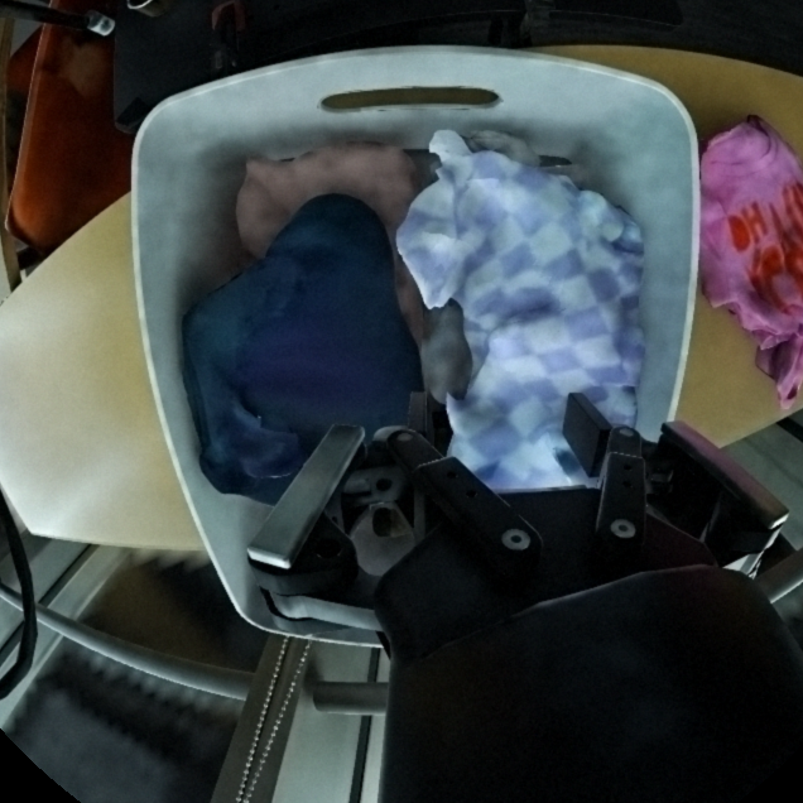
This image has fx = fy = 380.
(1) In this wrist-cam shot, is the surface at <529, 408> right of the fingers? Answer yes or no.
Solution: Yes.
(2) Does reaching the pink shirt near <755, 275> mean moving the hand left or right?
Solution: Right.
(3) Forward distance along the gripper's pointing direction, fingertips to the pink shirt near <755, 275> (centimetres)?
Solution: 13.2 centimeters.
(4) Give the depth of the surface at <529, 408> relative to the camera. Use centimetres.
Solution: 21.0 centimeters.
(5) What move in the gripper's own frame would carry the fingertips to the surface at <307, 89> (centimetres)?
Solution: Left by 9.3 centimeters; up by 15.6 centimeters; forward by 2.6 centimeters.
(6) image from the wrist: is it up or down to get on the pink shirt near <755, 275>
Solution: Up.
